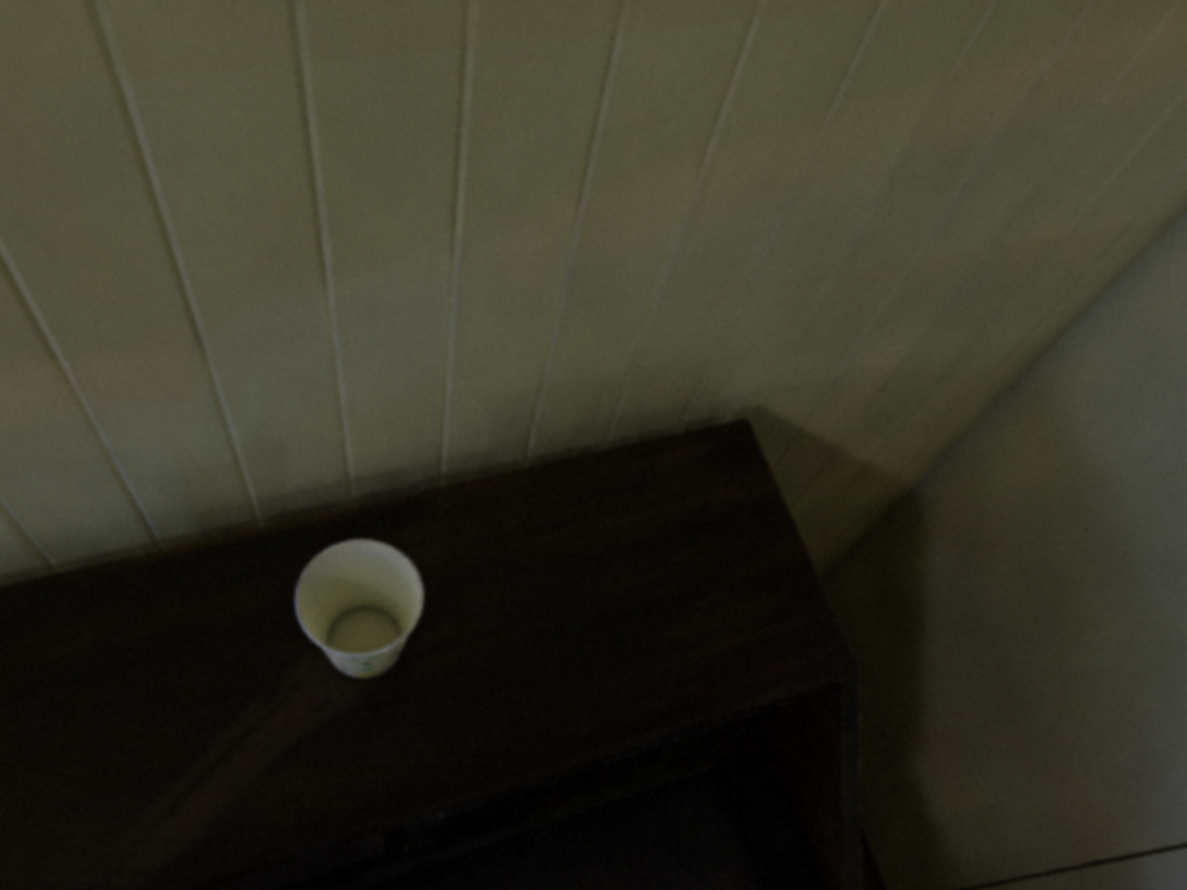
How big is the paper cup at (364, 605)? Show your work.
Physical size ~ 9.3 cm
Edge pixels: (315, 556), (404, 645)
Apparent size = sqrt((404 - 315)**2 + (645 - 556)**2) = 126 px
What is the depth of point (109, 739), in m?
0.769
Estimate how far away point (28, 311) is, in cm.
58.7
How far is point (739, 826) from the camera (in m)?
1.096
